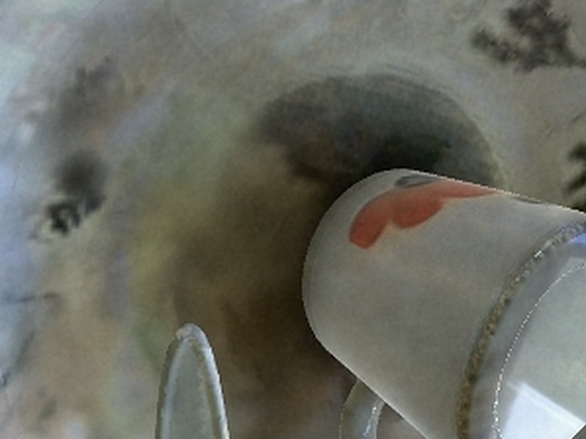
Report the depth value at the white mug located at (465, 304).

about 0.138 m

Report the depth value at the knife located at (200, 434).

about 0.090 m

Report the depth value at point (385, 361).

about 0.165 m

